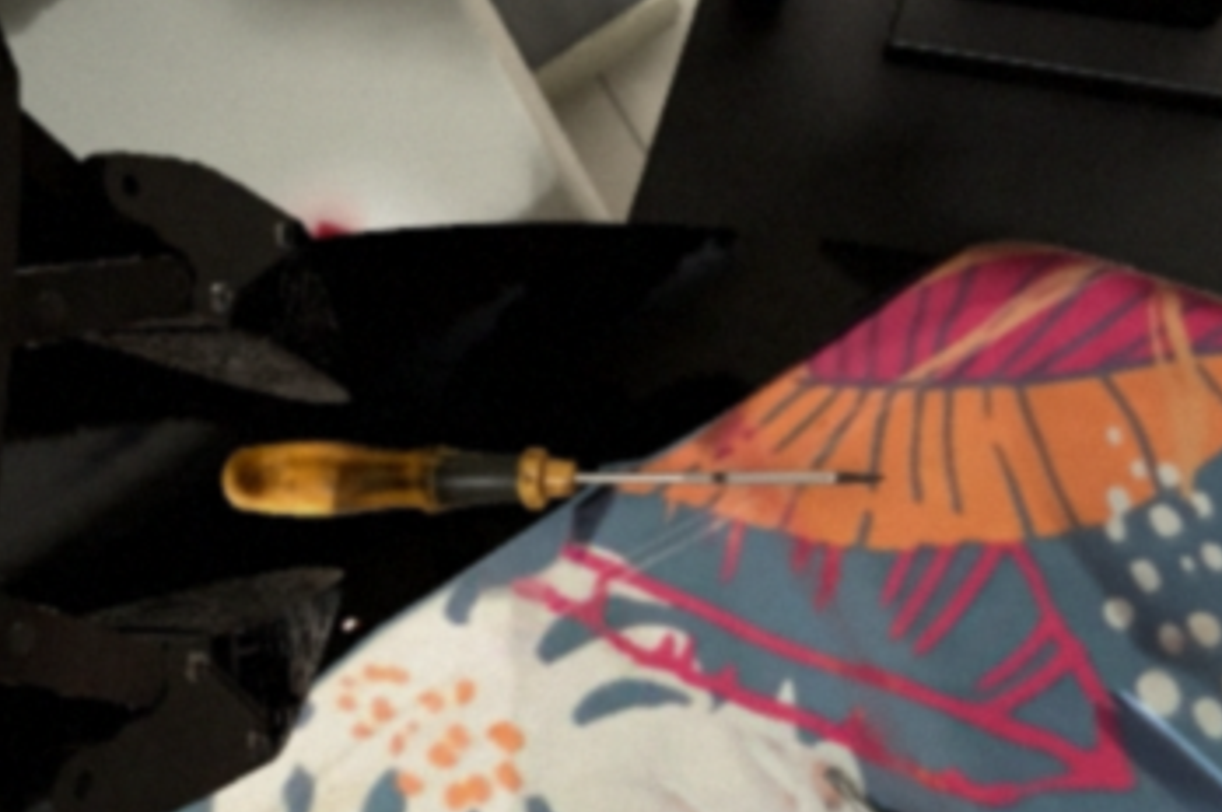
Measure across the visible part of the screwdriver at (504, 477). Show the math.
True span ≈ 16.5 cm
Endpoints: (224, 477), (885, 477)
Span in the image = 885 − 224 = 661 px
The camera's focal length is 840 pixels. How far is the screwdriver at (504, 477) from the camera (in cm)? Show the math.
Distance from the camera = focal length × true span / span in the image = 840 × 16.5 / 661 = 21.0 cm
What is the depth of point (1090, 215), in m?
0.63
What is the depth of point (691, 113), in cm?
72.4
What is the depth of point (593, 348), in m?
0.22
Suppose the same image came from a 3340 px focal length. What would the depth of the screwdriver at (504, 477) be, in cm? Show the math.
Distance from the camera = focal length × true span / span in the image = 3340 × 16.5 / 661 = 83.4 cm
